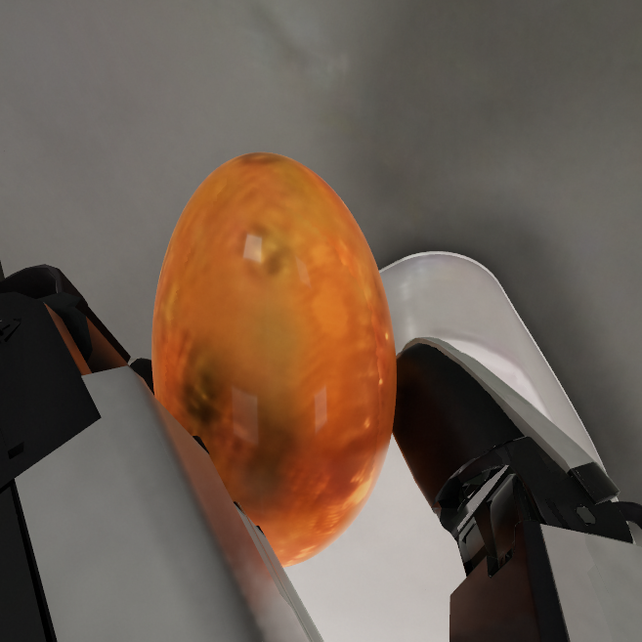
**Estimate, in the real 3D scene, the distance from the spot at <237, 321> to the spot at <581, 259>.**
215 mm

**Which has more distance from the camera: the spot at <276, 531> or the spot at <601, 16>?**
The spot at <601, 16>

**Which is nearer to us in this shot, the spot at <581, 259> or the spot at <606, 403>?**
The spot at <581, 259>

